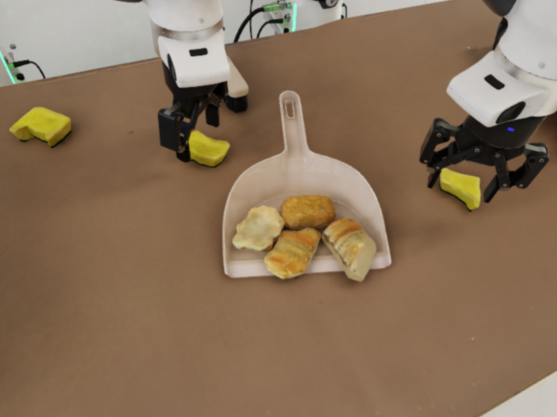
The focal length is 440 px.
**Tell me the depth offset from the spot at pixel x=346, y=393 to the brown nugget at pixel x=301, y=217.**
Close to 11 centimetres.

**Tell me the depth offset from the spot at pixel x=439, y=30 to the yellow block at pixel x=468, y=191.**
Close to -34 centimetres.

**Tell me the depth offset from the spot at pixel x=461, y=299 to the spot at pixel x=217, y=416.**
Close to -11 centimetres.

